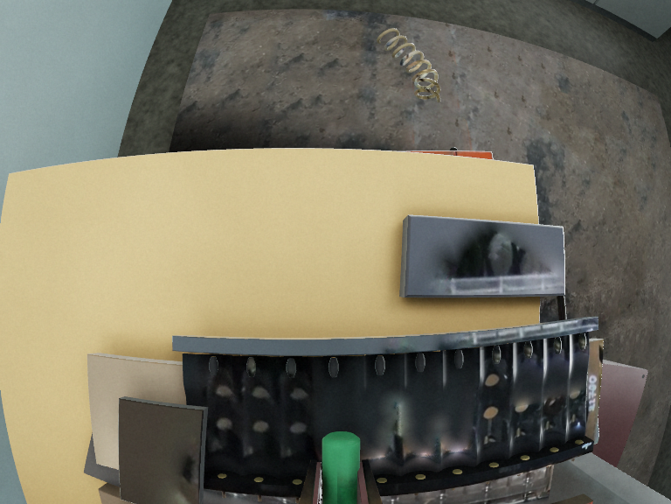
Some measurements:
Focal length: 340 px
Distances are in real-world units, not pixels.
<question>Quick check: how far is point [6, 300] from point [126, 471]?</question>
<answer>241 millimeters</answer>
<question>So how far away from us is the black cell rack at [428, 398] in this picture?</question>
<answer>200 millimeters</answer>
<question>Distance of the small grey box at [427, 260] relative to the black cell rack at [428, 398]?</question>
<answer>91 millimeters</answer>
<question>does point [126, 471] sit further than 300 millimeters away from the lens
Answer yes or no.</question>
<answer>no</answer>
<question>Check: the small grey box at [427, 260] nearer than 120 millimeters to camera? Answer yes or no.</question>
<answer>no</answer>
